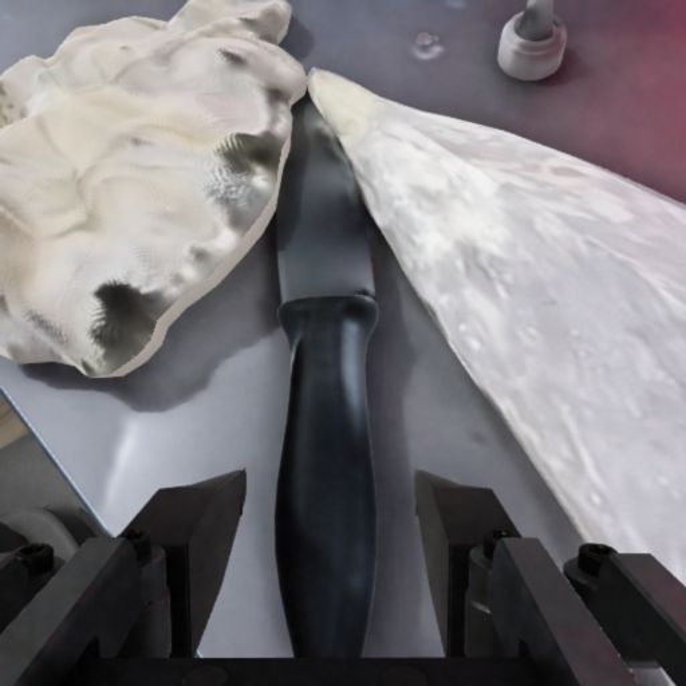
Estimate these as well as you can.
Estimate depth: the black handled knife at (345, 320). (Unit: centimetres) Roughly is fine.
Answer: 18 cm
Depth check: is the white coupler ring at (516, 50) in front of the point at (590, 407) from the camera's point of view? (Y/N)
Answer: N
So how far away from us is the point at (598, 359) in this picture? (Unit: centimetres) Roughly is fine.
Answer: 17 cm
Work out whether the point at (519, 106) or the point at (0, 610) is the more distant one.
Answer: the point at (519, 106)
